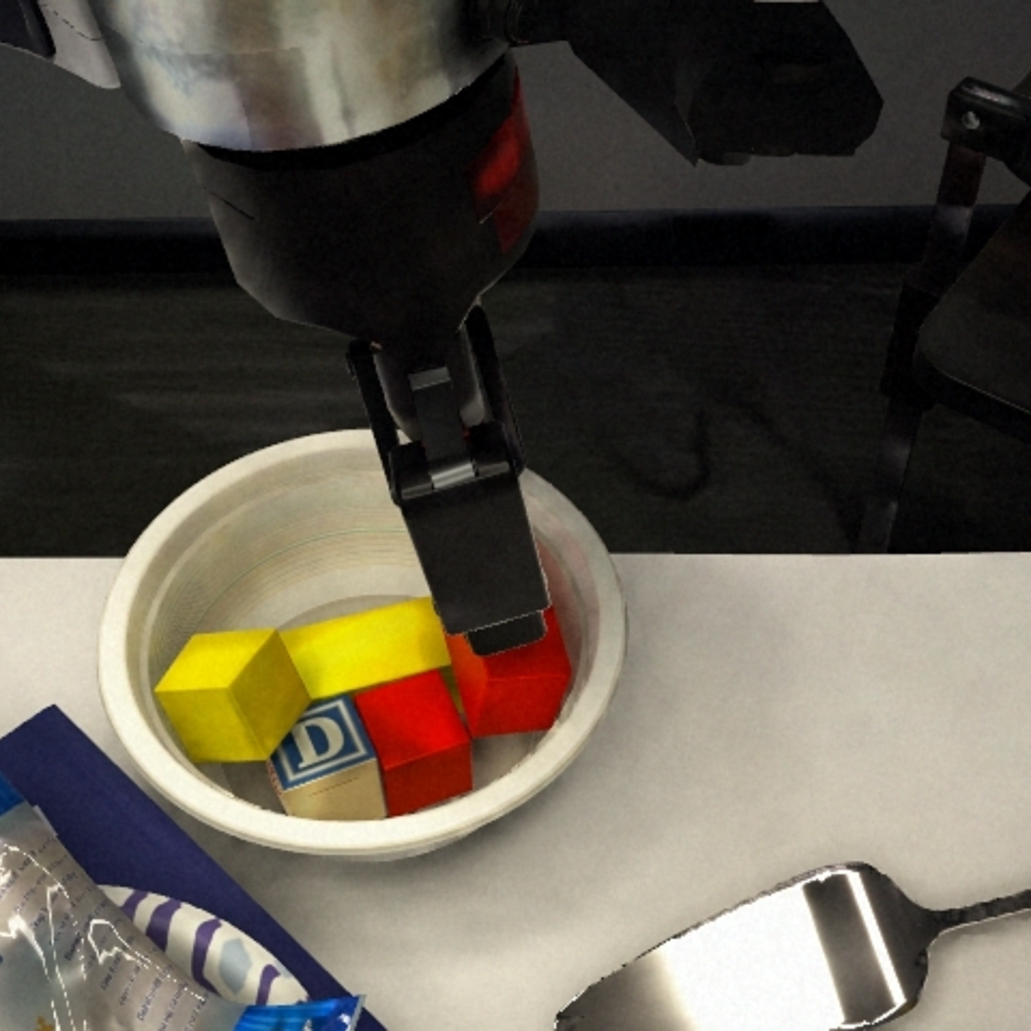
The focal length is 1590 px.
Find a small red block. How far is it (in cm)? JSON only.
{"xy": [432, 767], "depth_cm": 48.5}
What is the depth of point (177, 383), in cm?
172.4
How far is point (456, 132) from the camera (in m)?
0.323
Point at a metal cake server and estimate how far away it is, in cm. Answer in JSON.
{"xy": [800, 974], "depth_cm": 46.0}
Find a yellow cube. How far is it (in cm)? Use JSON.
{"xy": [209, 705], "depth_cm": 46.2}
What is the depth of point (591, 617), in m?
0.485
